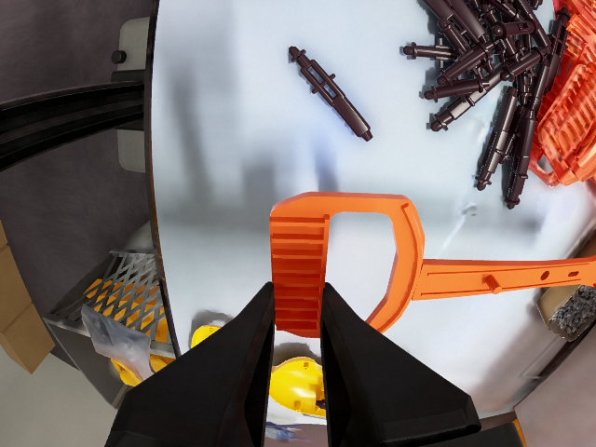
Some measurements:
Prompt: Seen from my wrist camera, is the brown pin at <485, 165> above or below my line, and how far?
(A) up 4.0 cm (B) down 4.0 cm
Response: A

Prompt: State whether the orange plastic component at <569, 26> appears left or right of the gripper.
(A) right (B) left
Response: A

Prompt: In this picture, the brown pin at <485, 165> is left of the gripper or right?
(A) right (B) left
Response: A

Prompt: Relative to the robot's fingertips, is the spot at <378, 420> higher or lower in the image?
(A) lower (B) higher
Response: A

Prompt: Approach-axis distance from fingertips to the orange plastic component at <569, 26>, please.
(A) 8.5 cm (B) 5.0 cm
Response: B

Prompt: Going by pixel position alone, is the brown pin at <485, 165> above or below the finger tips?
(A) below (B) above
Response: B

